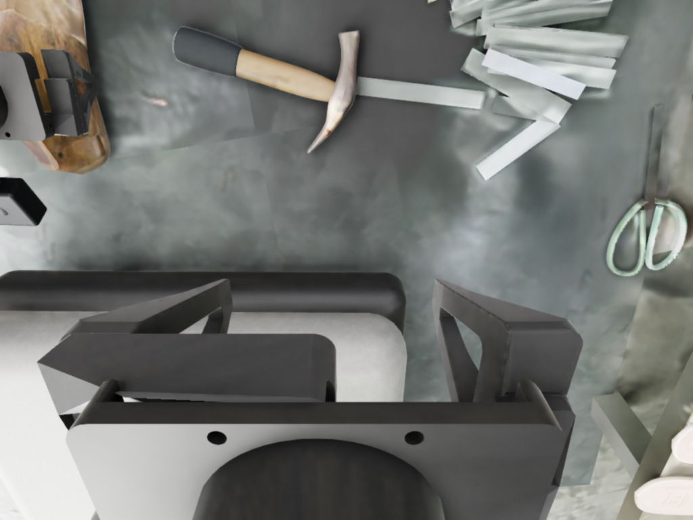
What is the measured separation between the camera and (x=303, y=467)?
81 millimetres

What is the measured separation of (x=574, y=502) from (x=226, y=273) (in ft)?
2.555

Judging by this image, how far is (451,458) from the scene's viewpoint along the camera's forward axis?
0.294 ft

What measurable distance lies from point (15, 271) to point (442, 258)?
1.704 feet

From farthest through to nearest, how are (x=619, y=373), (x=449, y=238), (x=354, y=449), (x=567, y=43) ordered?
1. (x=619, y=373)
2. (x=449, y=238)
3. (x=567, y=43)
4. (x=354, y=449)

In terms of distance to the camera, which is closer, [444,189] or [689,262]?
[444,189]

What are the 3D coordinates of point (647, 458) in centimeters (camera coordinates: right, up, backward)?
(34.3, -22.6, -48.8)

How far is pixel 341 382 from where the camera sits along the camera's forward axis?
0.413m

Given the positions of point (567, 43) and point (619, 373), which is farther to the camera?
point (619, 373)

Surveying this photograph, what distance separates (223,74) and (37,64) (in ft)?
0.539

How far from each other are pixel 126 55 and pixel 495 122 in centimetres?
39.9

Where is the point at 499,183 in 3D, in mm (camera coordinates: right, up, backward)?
(182, 91, -511)

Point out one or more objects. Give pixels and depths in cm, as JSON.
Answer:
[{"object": "loose grey strip", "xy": [467, 101], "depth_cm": 46.4}, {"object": "green handled scissors", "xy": [652, 164], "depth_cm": 49.1}, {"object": "hammer", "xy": [264, 72], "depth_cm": 43.1}, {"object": "flat strip", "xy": [549, 78], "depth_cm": 43.1}]

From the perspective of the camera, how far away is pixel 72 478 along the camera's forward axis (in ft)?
1.577

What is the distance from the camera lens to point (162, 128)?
1.574 feet

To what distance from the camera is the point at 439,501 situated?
3.72 inches

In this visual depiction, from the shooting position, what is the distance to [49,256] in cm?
55.6

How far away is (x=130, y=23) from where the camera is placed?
0.431 meters
